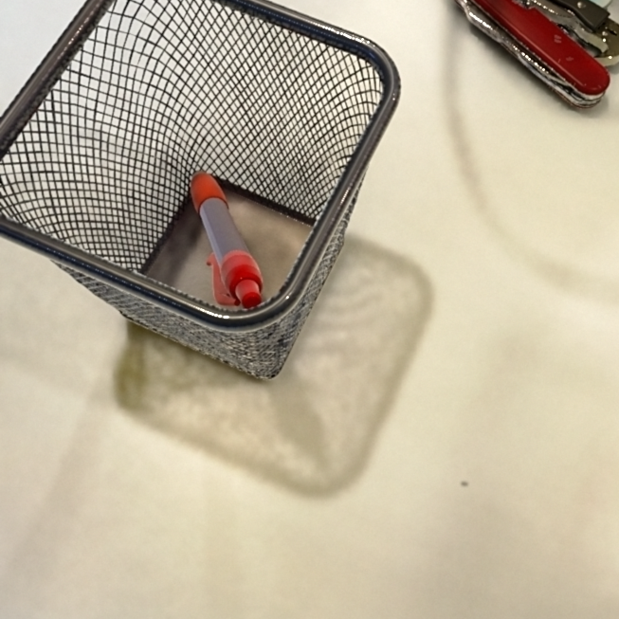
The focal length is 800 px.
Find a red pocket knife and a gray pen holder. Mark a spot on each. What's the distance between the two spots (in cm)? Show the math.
Red pocket knife: at (519, 34), depth: about 35.8 cm
Gray pen holder: at (238, 336), depth: about 23.7 cm
Difference in the image plane: about 16.5 cm
Depth difference = 35.8 - 23.7 = 12.1 cm
Distance = sqrt(difference in the image plane^2 + depth difference^2) = sqrt(16.5^2 + 12.1^2) = 20.5 cm
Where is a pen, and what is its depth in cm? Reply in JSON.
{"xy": [232, 275], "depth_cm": 22.1}
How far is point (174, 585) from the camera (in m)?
0.283
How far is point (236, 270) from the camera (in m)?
0.221
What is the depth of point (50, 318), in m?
0.318
